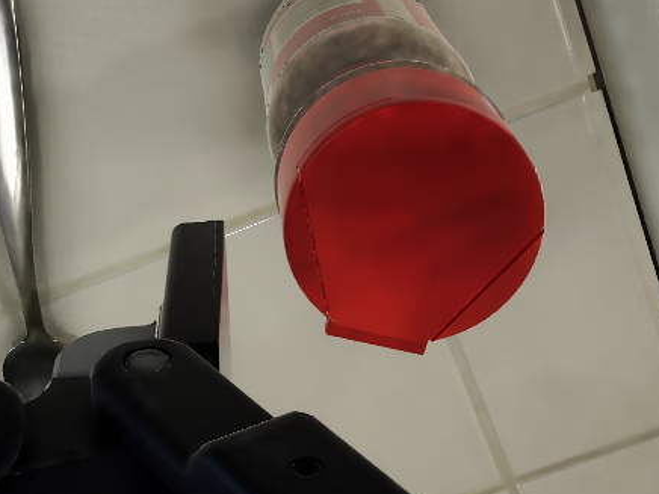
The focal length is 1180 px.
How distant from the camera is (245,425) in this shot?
4.31 inches

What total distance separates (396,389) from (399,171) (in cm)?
16.0

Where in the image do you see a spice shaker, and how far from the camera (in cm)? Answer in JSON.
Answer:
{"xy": [380, 123], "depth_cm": 18.8}

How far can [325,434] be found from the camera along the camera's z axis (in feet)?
0.332

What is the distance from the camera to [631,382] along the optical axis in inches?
13.69

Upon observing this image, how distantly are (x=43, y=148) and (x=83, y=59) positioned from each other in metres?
0.027

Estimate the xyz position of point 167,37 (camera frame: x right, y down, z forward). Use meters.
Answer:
(-0.041, -0.053, 0.296)

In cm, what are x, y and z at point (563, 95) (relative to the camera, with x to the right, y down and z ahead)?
(6.0, -3.9, 31.2)

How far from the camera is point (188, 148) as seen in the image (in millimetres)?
309

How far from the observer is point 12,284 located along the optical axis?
320 millimetres

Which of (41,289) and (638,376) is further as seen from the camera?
(638,376)

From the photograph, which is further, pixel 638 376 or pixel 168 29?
pixel 638 376

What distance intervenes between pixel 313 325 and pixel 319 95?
0.433 ft

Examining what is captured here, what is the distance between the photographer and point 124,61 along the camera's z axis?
0.977 feet

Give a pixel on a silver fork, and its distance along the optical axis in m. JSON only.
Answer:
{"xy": [2, 117], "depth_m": 0.292}

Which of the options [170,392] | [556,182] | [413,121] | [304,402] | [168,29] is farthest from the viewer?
[304,402]

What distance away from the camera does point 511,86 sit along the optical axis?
0.309 metres

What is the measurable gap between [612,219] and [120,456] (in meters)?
0.233

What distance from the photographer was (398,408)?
13.58 inches
